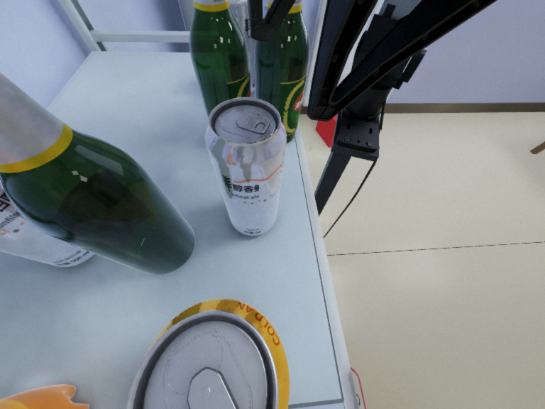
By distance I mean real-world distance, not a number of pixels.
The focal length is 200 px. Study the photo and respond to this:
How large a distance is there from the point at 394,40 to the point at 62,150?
17.0cm

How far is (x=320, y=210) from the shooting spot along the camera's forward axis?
0.693m

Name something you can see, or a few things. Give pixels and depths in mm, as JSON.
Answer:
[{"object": "green beer bottle", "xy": [103, 185], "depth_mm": 124}, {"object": "rack", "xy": [344, 371], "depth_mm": 209}]

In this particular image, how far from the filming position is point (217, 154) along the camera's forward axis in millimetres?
148

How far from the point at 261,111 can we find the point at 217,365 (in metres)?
0.163

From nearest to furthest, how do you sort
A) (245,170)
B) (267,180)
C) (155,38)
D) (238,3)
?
(245,170) < (267,180) < (238,3) < (155,38)

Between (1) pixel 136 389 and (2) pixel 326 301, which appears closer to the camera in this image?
(1) pixel 136 389

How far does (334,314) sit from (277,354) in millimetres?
177

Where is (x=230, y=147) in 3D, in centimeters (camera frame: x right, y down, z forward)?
(-3.0, -4.1, 14.2)

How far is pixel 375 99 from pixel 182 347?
0.408m

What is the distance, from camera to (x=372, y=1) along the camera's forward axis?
0.200 feet

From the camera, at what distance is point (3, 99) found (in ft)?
0.280

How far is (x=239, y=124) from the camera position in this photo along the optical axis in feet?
0.496

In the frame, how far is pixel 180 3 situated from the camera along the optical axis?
36.61 inches

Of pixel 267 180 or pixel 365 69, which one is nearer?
pixel 365 69

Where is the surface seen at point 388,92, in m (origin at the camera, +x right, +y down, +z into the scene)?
(0.194, -0.187, 0.334)

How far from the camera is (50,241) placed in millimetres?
200

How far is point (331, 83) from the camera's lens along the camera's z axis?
0.091 meters
